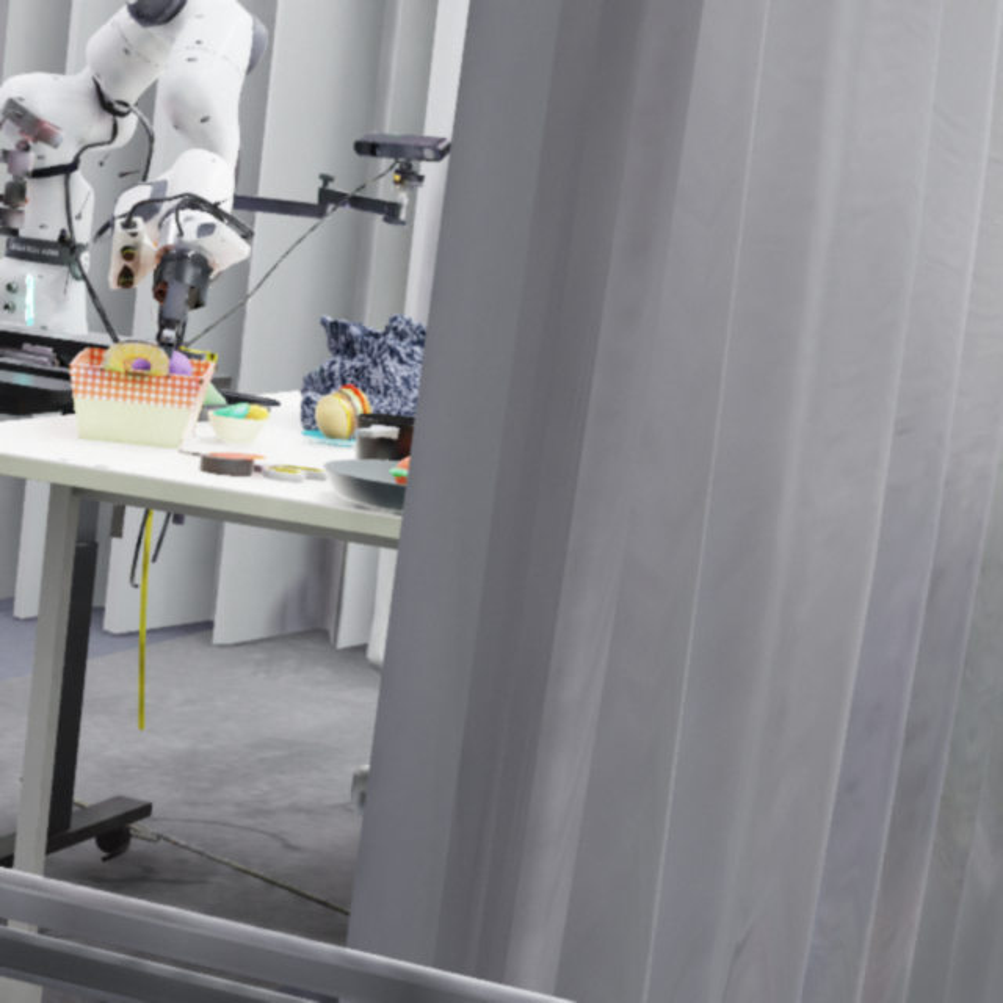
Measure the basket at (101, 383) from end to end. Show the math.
Real size ≈ 18.1 cm
Edges: (72, 385), (203, 399)
Apparent size = √((203 − 72)² + (399 − 385)²) = 132 px
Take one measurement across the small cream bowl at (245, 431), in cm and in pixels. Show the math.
Real size ≈ 6.5 cm
Edges: (211, 425), (259, 433)
Apparent size = √((259 − 211)² + (433 − 425)²) = 49 px
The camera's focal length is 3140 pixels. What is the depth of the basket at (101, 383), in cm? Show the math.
Depth = focal length × real size / apparent size = 3140 × 18.1 / 132 = 430.6 cm
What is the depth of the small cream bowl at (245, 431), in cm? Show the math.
Depth = focal length × real size / apparent size = 3140 × 6.5 / 49 = 416.5 cm
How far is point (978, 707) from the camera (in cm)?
394.3
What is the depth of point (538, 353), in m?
2.195
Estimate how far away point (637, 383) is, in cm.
237.1
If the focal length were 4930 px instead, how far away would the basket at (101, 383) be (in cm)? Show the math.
Depth = focal length × real size / apparent size = 4930 × 18.1 / 132 = 676.0 cm
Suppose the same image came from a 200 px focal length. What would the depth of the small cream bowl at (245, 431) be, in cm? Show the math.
Depth = focal length × real size / apparent size = 200 × 6.5 / 49 = 26.5 cm
